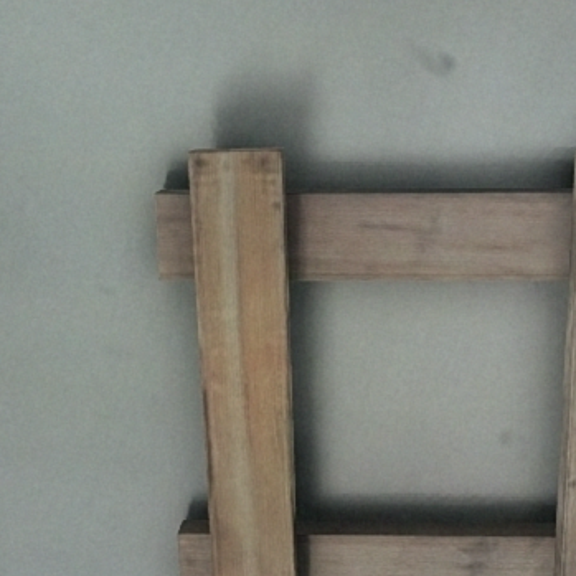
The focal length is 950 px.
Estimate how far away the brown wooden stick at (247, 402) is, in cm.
19.4
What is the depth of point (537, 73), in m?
0.19
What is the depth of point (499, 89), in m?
0.19
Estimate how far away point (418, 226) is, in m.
0.19
